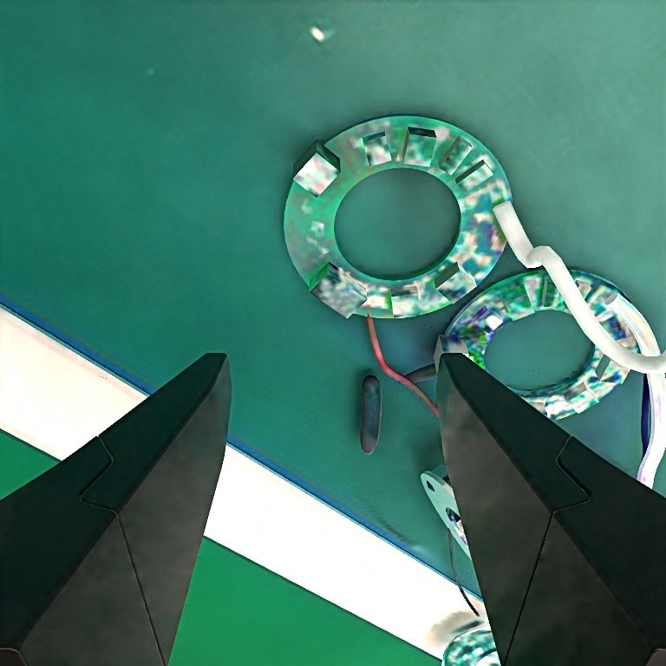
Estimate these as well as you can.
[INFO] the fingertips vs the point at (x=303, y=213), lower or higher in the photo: lower
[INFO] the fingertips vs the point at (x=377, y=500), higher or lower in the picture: higher
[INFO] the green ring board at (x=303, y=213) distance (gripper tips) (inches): 2.3
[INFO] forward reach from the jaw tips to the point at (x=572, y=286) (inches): 1.6
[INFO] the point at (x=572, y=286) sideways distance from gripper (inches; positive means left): -2.3
